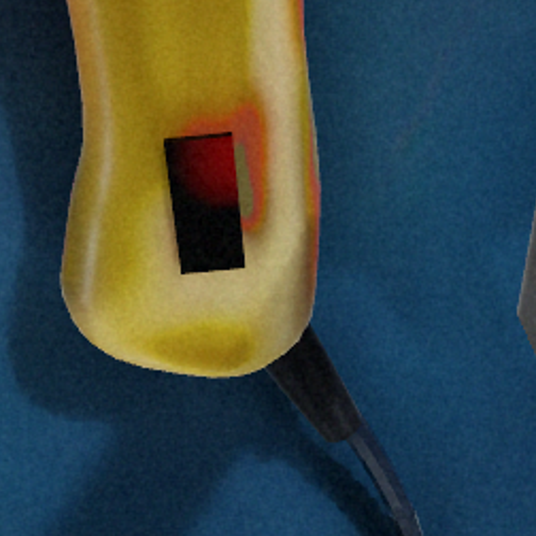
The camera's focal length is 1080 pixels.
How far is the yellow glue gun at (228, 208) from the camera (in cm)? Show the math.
Physical size: about 2.8 cm
Opposite edges: (66, 231), (319, 196)
Size in the image = sqrt((319 - 66)^2 + (231 - 196)^2) = 255 px
Depth = focal length * physical size / size in the image = 1080 * 2.8 / 255 = 11.9 cm
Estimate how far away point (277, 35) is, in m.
0.105
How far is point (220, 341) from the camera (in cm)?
12.2
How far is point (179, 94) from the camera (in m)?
0.108
